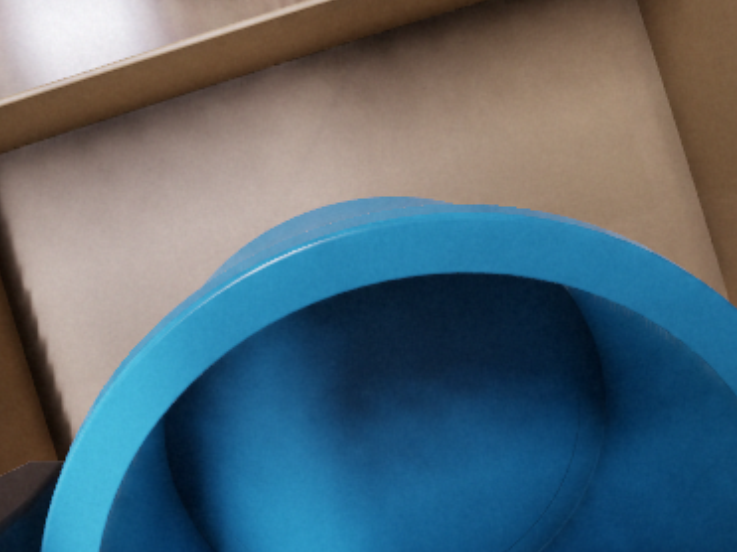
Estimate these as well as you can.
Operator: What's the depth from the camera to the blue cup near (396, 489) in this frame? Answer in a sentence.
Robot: From the viewpoint of this photo, the blue cup near (396, 489) is 137 millimetres away.
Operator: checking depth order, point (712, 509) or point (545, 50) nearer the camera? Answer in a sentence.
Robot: Checking point (712, 509) against point (545, 50), the one with less depth is point (712, 509).
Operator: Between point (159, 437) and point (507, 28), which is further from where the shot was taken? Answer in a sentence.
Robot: In this photo, of point (507, 28) and point (159, 437), the more distant one is point (507, 28).
